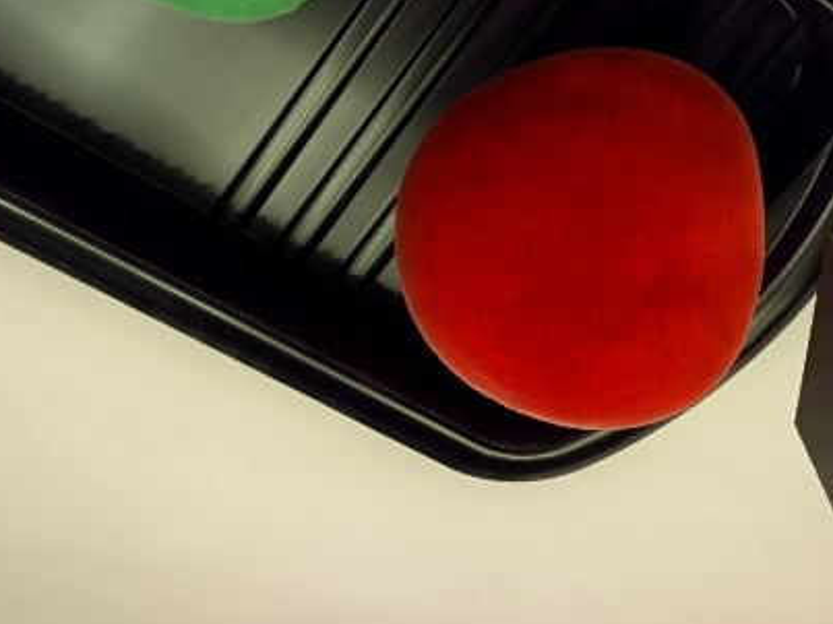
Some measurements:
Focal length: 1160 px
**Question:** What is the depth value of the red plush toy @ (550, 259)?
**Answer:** 20.9 cm

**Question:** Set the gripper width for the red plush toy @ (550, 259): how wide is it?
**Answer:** 7.2 cm

